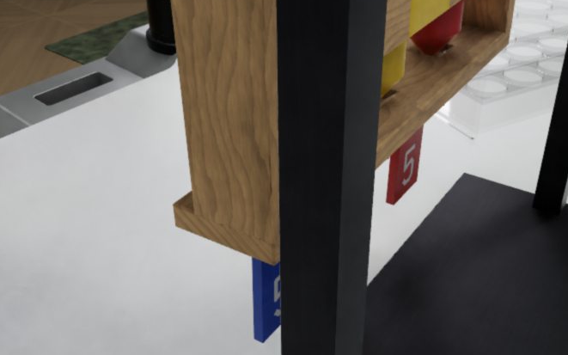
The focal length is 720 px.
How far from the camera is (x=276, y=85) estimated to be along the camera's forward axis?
7.82 inches

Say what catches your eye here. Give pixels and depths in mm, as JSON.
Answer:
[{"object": "black stand", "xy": [546, 298], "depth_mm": 370}]

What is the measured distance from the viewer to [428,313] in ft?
1.185

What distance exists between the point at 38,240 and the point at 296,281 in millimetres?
310

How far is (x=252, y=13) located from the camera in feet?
0.610

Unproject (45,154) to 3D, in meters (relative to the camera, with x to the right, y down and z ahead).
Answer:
(-0.176, -0.017, 0.529)

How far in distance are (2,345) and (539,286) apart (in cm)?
27.9

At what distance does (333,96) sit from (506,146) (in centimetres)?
42.1

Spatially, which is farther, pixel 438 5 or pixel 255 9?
pixel 438 5

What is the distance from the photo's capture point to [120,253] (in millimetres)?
429

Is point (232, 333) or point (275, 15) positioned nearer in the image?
point (275, 15)

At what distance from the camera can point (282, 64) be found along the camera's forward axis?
0.473 feet

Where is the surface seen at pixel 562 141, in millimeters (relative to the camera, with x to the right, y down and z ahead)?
(157, -20, 409)

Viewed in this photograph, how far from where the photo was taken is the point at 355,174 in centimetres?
15.4

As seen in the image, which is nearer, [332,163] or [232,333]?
[332,163]

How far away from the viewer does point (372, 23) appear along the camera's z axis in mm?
140

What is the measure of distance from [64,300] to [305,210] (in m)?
0.273

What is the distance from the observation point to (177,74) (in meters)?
0.647
